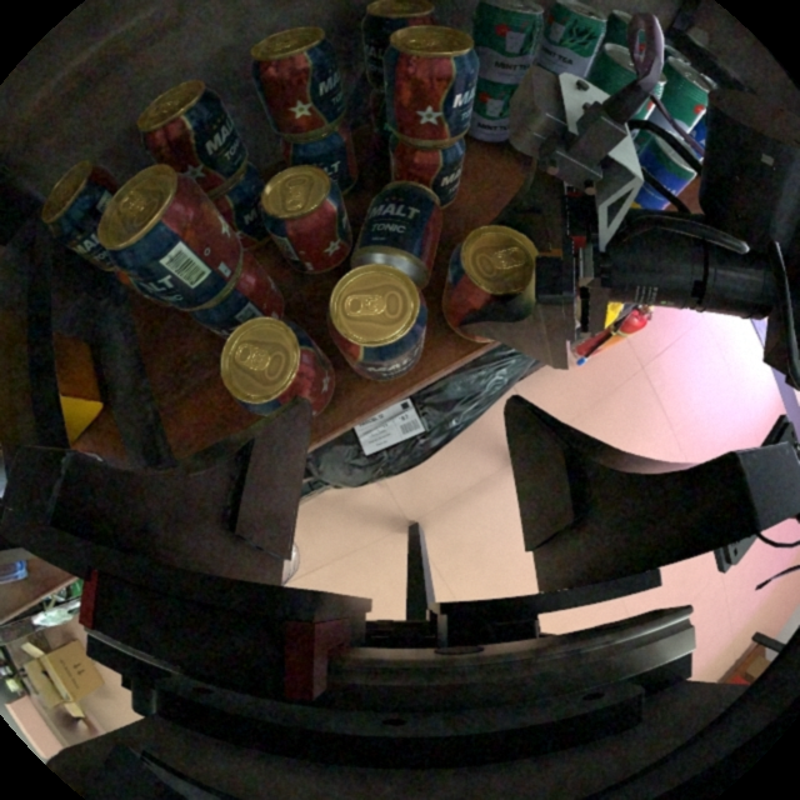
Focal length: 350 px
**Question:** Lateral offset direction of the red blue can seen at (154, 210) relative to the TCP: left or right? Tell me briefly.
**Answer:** From what I can see, left.

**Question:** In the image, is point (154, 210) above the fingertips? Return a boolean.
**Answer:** True.

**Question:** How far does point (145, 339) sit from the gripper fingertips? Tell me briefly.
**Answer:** 0.323 m in a straight line.

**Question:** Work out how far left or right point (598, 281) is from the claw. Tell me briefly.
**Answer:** Looks like 0.084 m to the right.

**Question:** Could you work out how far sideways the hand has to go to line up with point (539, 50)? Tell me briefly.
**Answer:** 0.153 m to the right, approximately.

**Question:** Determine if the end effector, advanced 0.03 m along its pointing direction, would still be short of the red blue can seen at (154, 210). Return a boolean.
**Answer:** true

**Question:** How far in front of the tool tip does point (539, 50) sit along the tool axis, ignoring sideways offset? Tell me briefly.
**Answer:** 0.378 m more.

